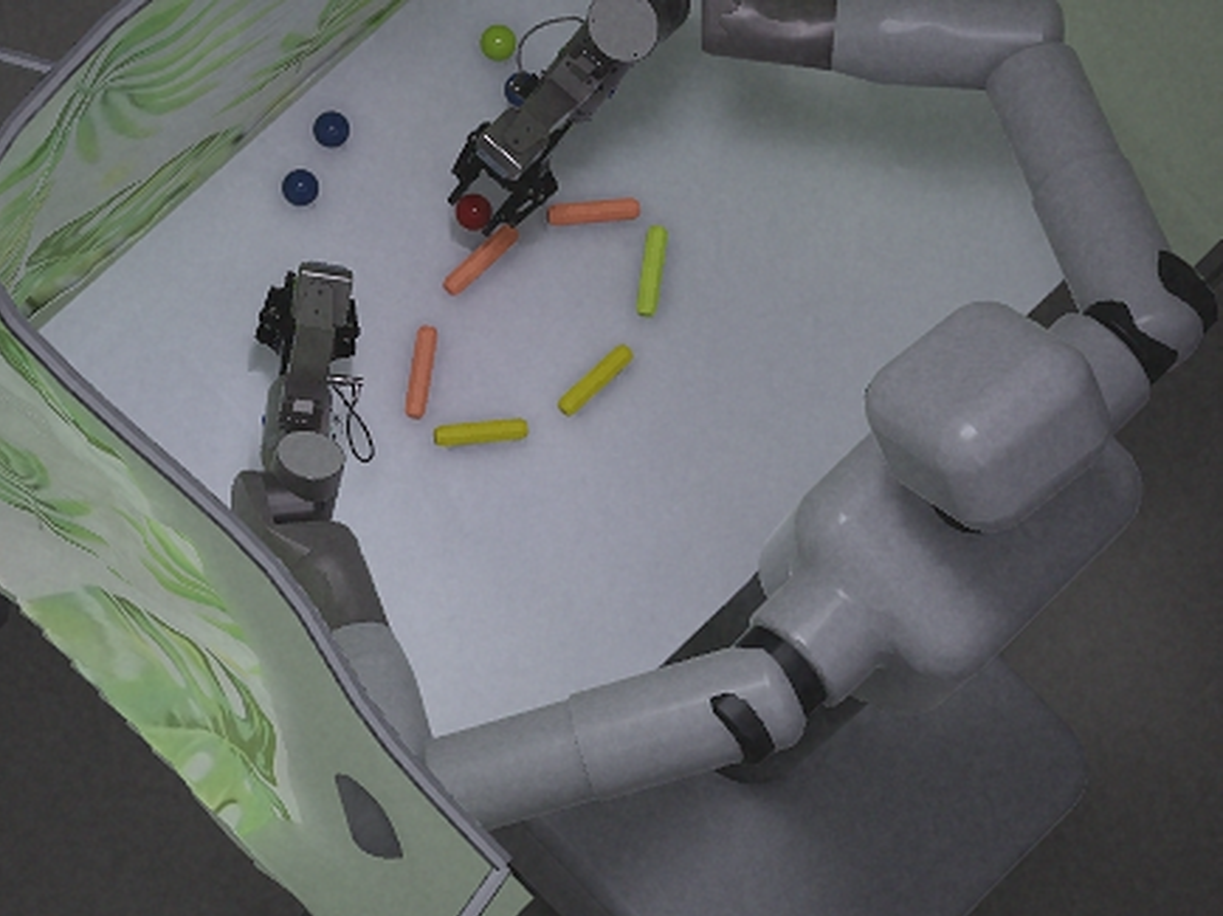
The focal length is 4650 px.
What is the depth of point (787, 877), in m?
4.630
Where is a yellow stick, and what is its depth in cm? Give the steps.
Pixel: (519, 432)
Endpoints: (434, 436), (526, 428)
Size in pixels = √((526 − 434)² + (436 − 428)²) = 92 px
Physical size ≈ 8.4 cm
Depth = focal length × physical size ÷ size in pixels = 4650 × 8.4 ÷ 92 = 424.6 cm
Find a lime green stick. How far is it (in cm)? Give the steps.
Pixel: (652, 271)
Endpoints: (645, 316), (658, 225)
Size in pixels = √((658 − 645)² + (316 − 225)²) = 92 px
Physical size ≈ 8.7 cm
Depth = focal length × physical size ÷ size in pixels = 4650 × 8.7 ÷ 92 = 439.7 cm
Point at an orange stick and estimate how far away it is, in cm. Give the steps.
Pixel: (429, 350)
Endpoints: (413, 419), (428, 327)
Size in pixels = √((428 − 413)² + (419 − 327)²) = 93 px
Physical size ≈ 8.5 cm
Depth = focal length × physical size ÷ size in pixels = 4650 × 8.5 ÷ 93 = 425.0 cm
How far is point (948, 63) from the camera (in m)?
3.947
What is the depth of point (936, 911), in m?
4.643
